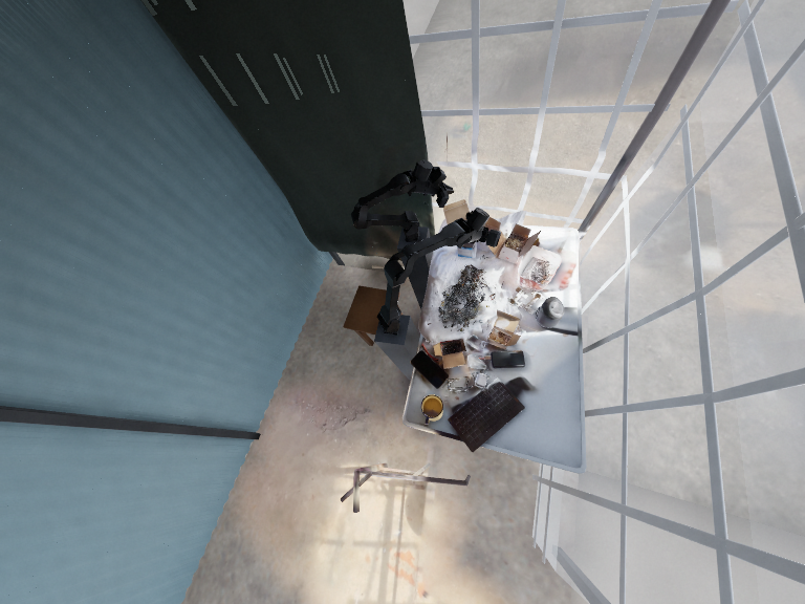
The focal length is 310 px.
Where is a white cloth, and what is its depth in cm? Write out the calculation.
Pixel: (440, 270)
Edge pixels: (428, 274), (511, 278)
Size in the image = √((511 - 428)² + (278 - 274)²) = 83 px
Actual size ≈ 37.0 cm
Distance from the camera = focal length × actual size / size in the image = 310 × 37.0 / 83 = 138.2 cm
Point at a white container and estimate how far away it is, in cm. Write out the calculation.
Pixel: (548, 256)
Edge pixels: (530, 289), (545, 249)
Size in the image = √((545 - 530)² + (289 - 249)²) = 43 px
Actual size ≈ 19.0 cm
Distance from the camera = focal length × actual size / size in the image = 310 × 19.0 / 43 = 137.0 cm
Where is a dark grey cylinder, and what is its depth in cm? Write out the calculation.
Pixel: (545, 319)
Edge pixels: (539, 324), (561, 302)
Size in the image = √((561 - 539)² + (324 - 302)²) = 31 px
Actual size ≈ 11.7 cm
Distance from the camera = focal length × actual size / size in the image = 310 × 11.7 / 31 = 117.0 cm
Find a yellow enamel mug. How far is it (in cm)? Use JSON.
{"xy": [430, 409], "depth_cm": 119.1}
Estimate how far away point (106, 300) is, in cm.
124.9
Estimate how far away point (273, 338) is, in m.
2.200
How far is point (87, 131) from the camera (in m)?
1.108
